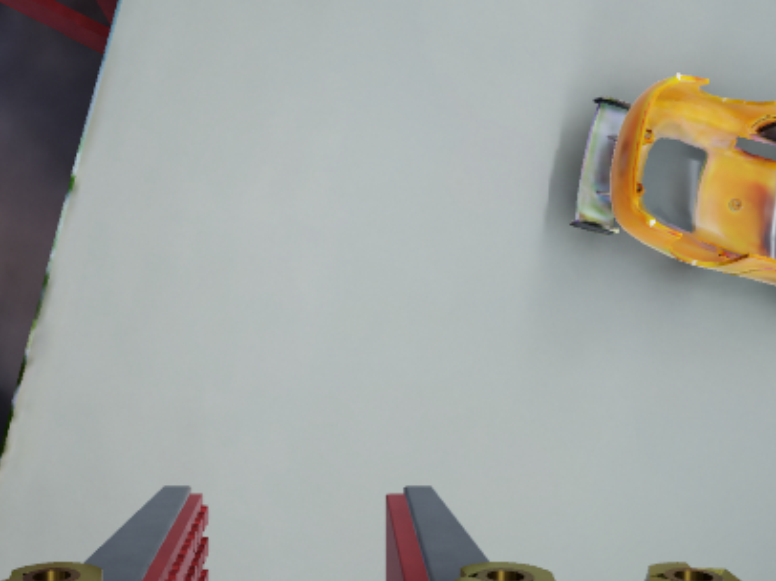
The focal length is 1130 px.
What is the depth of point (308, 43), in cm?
38.9
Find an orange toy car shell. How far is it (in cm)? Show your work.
Location: (685, 159)
Opposite edges: (690, 263), (732, 99)
Span in pixels = sqrt((732 - 690)**2 + (263 - 99)**2) = 169 px
Real span ~ 5.5 cm
Depth = focal length * real span / span in pixels = 1130 * 5.5 / 169 = 36.8 cm
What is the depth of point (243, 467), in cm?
36.7
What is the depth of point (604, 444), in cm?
36.7
